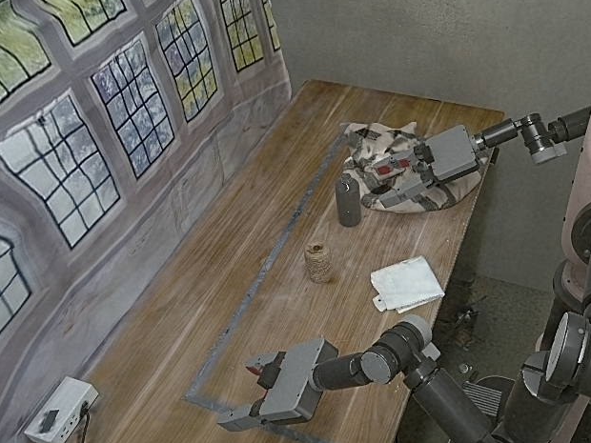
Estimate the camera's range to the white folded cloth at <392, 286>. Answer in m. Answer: It's 1.51 metres away.
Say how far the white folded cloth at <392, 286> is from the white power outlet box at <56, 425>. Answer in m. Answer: Around 0.81 metres.
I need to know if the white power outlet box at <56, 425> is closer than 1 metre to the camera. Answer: No
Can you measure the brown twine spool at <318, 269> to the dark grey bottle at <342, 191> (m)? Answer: About 0.22 metres, straight-line.
